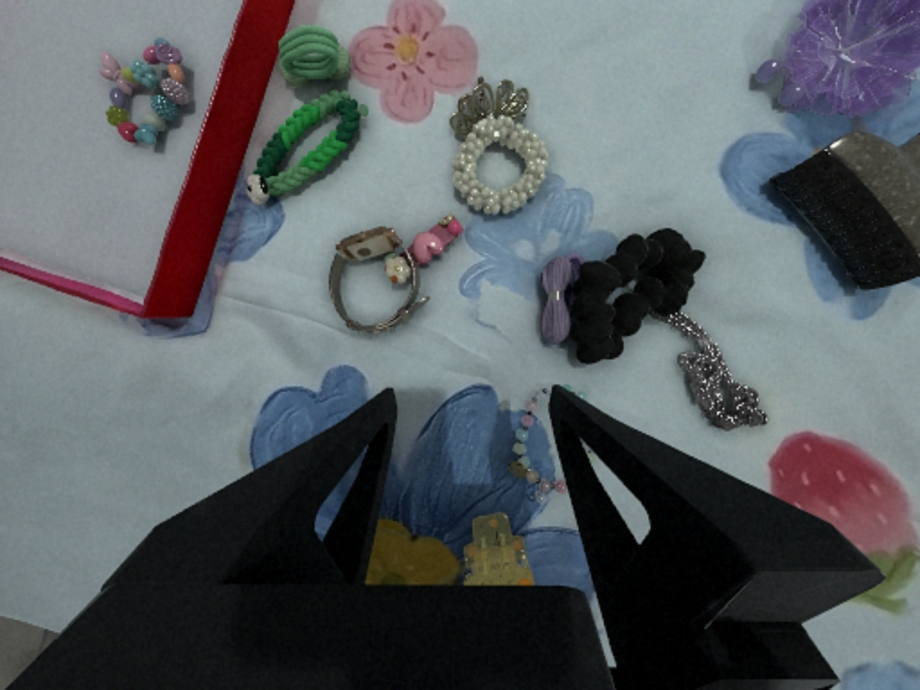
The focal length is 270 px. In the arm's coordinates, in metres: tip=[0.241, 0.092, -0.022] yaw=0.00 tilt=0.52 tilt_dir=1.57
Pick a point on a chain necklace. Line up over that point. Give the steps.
Chain necklace: pixel (719, 372)
Spot straight below the gripper: (470, 377)
Offset right in the picture: about 0.165 m
Offset up in the picture: about -0.001 m
Picture right, in the arm's axes = (cos(yaw), sin(yaw)) = (cos(0.00), sin(0.00)) = (1.000, 0.000)
Picture up, in the arm's axes = (-sin(yaw), cos(yaw)) = (0.000, 1.000)
Move = offset right * picture right + offset up * picture up = 0.165 * (1.000, 0.000) + (-0.001) * (0.000, 1.000) = (0.165, -0.001) m
Target = tip + move = (0.241, 0.092) + (0.165, -0.001) = (0.406, 0.091) m
Distance to move = sqrt(0.165^2 + (-0.001)^2) = 0.165 m
Lined up already (within 0.02 m)? 0.165 >= 0.02, so no
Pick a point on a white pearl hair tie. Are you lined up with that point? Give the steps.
White pearl hair tie: pixel (538, 151)
Spot straight below the gripper: (470, 377)
Offset right in the picture: about 0.046 m
Offset up in the picture: about 0.143 m
Picture right, in the arm's axes = (cos(yaw), sin(yaw)) = (cos(0.00), sin(0.00)) = (1.000, 0.000)
Picture up, in the arm's axes = (-sin(yaw), cos(yaw)) = (0.000, 1.000)
Move = offset right * picture right + offset up * picture up = 0.046 * (1.000, 0.000) + 0.143 * (0.000, 1.000) = (0.046, 0.143) m
Target = tip + move = (0.241, 0.092) + (0.046, 0.143) = (0.287, 0.235) m
Distance to move = sqrt(0.046^2 + 0.143^2) = 0.150 m
Lined up (within 0.02 m)? 0.150 >= 0.02, so no
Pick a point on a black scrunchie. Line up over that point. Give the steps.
Black scrunchie: pixel (660, 252)
Spot straight below the gripper: (470, 377)
Offset right in the picture: about 0.110 m
Offset up in the picture: about 0.072 m
Picture right, in the arm's axes = (cos(yaw), sin(yaw)) = (cos(0.00), sin(0.00)) = (1.000, 0.000)
Picture up, in the arm's axes = (-sin(yaw), cos(yaw)) = (0.000, 1.000)
Move = offset right * picture right + offset up * picture up = 0.110 * (1.000, 0.000) + 0.072 * (0.000, 1.000) = (0.110, 0.072) m
Target = tip + move = (0.241, 0.092) + (0.110, 0.072) = (0.351, 0.164) m
Distance to move = sqrt(0.110^2 + 0.072^2) = 0.131 m
Lined up already (within 0.02 m)? 0.131 >= 0.02, so no
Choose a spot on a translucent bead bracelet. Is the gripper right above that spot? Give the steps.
Translucent bead bracelet: pixel (530, 475)
Spot straight below the gripper: (470, 377)
Offset right in the picture: about 0.038 m
Offset up in the picture: about -0.063 m
Picture right, in the arm's axes = (cos(yaw), sin(yaw)) = (cos(0.00), sin(0.00)) = (1.000, 0.000)
Picture up, in the arm's axes = (-sin(yaw), cos(yaw)) = (0.000, 1.000)
Move = offset right * picture right + offset up * picture up = 0.038 * (1.000, 0.000) + (-0.063) * (0.000, 1.000) = (0.038, -0.063) m
Target = tip + move = (0.241, 0.092) + (0.038, -0.063) = (0.279, 0.029) m
Distance to move = sqrt(0.038^2 + (-0.063)^2) = 0.074 m
Lined up (within 0.02 m)? 0.074 >= 0.02, so no
